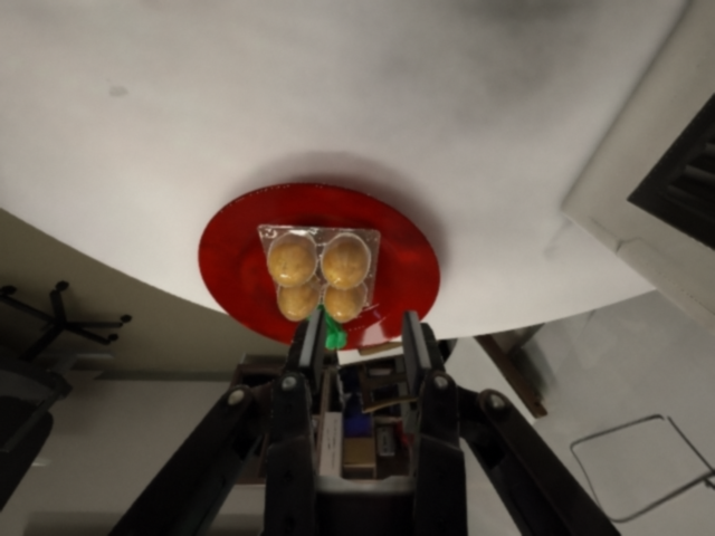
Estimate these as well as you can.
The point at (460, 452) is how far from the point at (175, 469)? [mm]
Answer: 82 mm
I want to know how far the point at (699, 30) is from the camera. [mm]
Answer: 129 mm
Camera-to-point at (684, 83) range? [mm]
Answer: 135 mm
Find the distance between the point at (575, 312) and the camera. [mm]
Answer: 329 mm
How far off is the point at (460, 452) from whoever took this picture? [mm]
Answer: 68 mm
